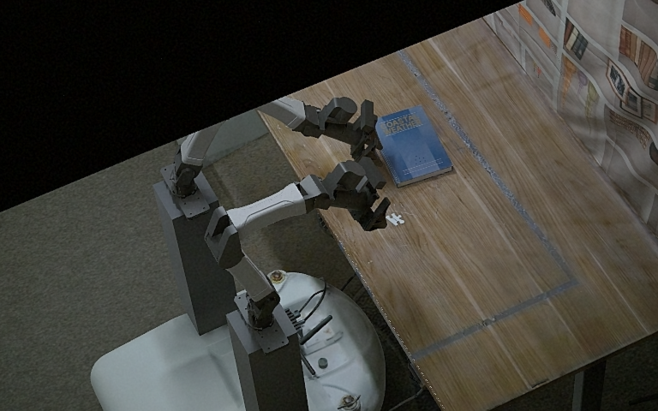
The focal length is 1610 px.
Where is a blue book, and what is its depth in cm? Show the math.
Position in the image: (410, 136)
Edges: (383, 160), (436, 134)
Apparent size = √((436 − 383)² + (160 − 134)²) = 59 px
Physical size ≈ 17.1 cm
Distance = focal length × physical size / apparent size = 1610 × 17.1 / 59 = 466.6 cm
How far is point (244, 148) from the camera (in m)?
5.699
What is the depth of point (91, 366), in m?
5.175
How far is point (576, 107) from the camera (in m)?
4.378
